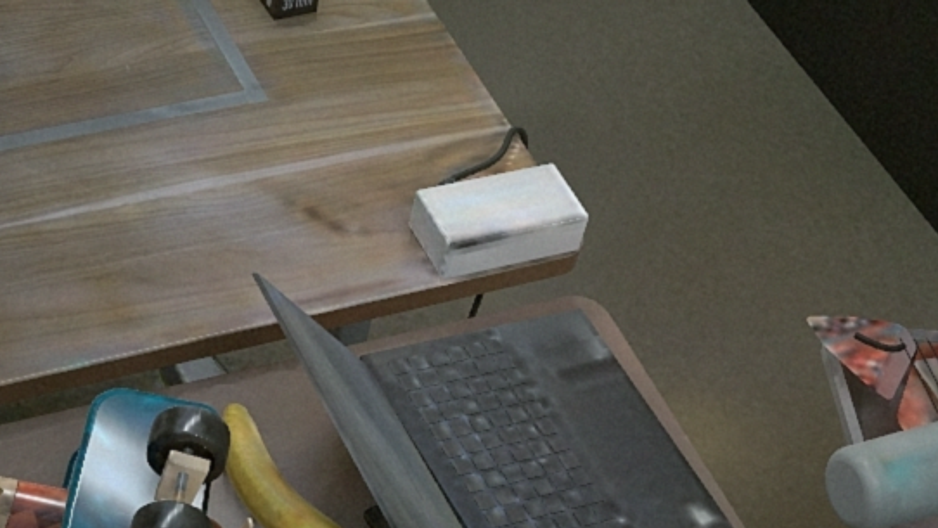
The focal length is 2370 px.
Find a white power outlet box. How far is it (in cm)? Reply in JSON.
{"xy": [501, 227], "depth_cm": 205.5}
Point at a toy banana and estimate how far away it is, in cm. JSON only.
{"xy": [246, 476], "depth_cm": 187.9}
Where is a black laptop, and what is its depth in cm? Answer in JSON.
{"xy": [566, 490], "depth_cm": 195.1}
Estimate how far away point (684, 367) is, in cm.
329.3
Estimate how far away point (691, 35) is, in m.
3.81
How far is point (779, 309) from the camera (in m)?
3.41
